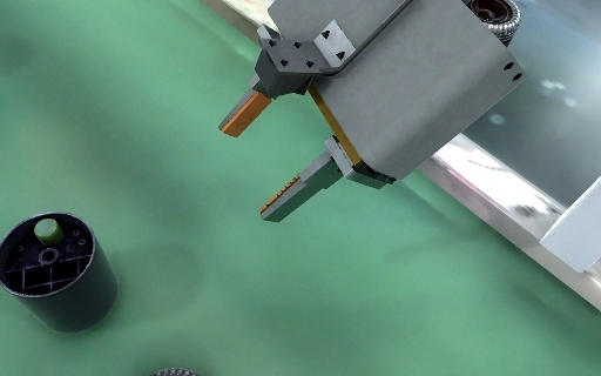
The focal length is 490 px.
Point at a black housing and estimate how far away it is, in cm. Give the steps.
Position in the image: (60, 254)
Endpoints: (15, 225), (105, 315)
Span in pixels = √((105 − 15)² + (315 − 225)²) = 127 px
Actual span ≈ 8.9 cm
Depth = focal length × actual span ÷ span in pixels = 490 × 8.9 ÷ 127 = 34.3 cm
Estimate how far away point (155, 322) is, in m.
0.371
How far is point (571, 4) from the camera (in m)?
0.609
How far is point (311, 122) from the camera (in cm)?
49.7
